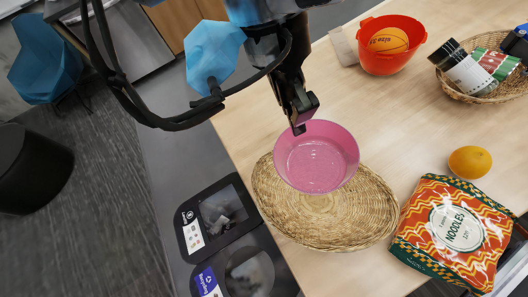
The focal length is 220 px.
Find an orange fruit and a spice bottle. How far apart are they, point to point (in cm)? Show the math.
Orange fruit: pixel (477, 164), depth ≈ 35.5 cm
Spice bottle: pixel (475, 78), depth ≈ 40.5 cm
Gap across the image ≈ 16.2 cm
Depth gap = 40.5 - 35.5 = 5.0 cm
Straight-line distance = sqrt(gap across the image^2 + depth gap^2) = sqrt(16.2^2 + 5.0^2) = 17.0 cm
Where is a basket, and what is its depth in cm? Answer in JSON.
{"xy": [316, 205], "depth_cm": 40.2}
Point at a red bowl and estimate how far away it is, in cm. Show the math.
Position in the image: (373, 62)
Edges: (389, 15), (395, 72)
Size in the image = sqrt((395 - 389)^2 + (72 - 15)^2) = 57 px
Real size ≈ 14.3 cm
Depth = focal length * real size / size in the image = 220 * 14.3 / 57 = 55.2 cm
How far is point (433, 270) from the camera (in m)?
0.32
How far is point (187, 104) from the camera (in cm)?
212.5
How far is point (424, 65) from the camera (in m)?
0.53
